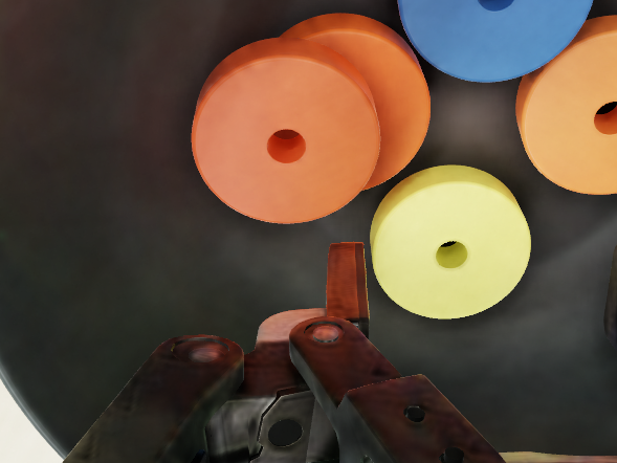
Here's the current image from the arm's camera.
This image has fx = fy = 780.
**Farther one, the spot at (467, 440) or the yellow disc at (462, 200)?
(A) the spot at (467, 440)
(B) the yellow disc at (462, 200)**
B

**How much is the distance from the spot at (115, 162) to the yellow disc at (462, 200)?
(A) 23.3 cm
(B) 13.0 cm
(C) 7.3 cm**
C

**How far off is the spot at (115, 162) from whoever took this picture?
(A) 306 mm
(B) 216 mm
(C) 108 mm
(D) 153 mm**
D

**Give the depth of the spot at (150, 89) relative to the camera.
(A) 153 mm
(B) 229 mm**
A

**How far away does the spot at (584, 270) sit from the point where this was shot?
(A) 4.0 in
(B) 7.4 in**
B

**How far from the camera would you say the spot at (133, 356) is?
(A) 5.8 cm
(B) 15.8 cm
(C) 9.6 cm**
B

